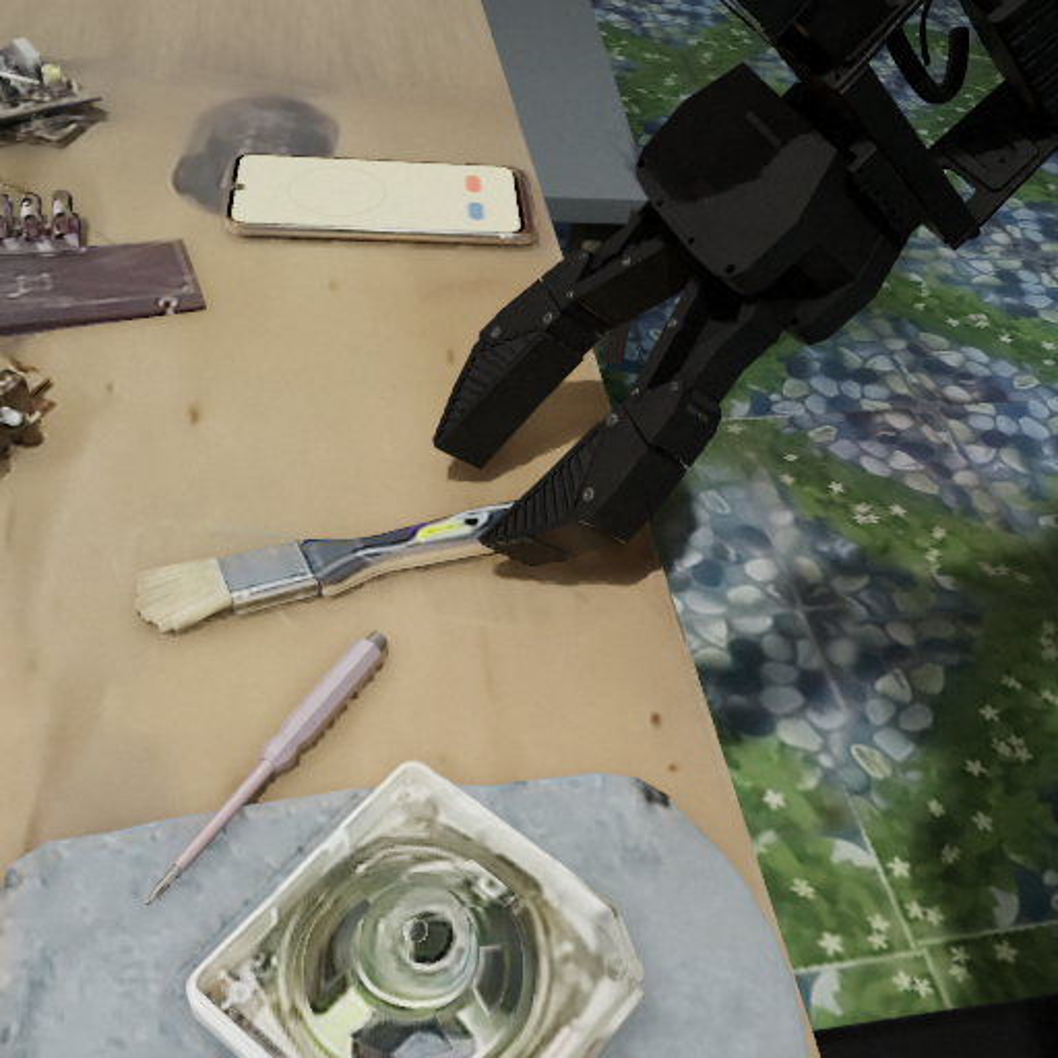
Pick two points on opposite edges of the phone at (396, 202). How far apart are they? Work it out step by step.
Actual span: about 16.5 cm
Opposite edges: (229, 194), (535, 209)
Span in the image = sqrt((535 - 229)^2 + (209 - 194)^2) = 306 px
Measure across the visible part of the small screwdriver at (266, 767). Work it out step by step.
Actual span: about 12.1 cm
Opposite edges: (149, 905), (382, 633)
Span in the image = sqrt((382 - 149)^2 + (905 - 633)^2) = 358 px
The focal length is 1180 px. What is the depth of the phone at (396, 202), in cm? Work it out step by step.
Distance from the camera = focal length * actual span / span in the image = 1180 * 16.5 / 306 = 63.6 cm
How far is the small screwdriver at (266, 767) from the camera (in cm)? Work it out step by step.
Distance from the camera = focal length * actual span / span in the image = 1180 * 12.1 / 358 = 39.9 cm
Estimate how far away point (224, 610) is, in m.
0.438
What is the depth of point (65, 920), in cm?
35.2
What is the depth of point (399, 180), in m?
0.660
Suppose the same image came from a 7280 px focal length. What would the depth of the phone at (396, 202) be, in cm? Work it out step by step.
Distance from the camera = focal length * actual span / span in the image = 7280 * 16.5 / 306 = 392.5 cm
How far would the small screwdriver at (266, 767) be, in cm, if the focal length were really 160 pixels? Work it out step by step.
Distance from the camera = focal length * actual span / span in the image = 160 * 12.1 / 358 = 5.4 cm
